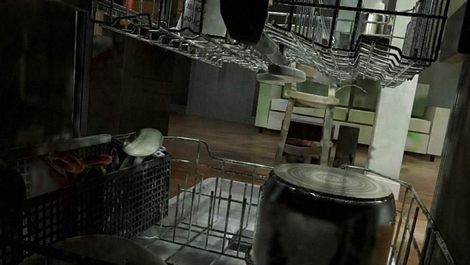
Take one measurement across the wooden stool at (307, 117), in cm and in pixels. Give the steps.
True size ≈ 30.6 cm
Endpoints: (285, 114), (332, 122)
Size in pixels = sqrt((332 - 285)^2 + (122 - 114)^2) = 48 px
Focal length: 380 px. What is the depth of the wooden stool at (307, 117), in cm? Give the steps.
Depth = focal length * true size / size in pixels = 380 * 30.6 / 48 = 242.2 cm
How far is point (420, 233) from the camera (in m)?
1.704
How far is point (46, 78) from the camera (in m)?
0.545
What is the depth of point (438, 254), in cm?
44.4
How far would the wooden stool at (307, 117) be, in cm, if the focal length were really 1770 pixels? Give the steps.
Depth = focal length * true size / size in pixels = 1770 * 30.6 / 48 = 1128.4 cm
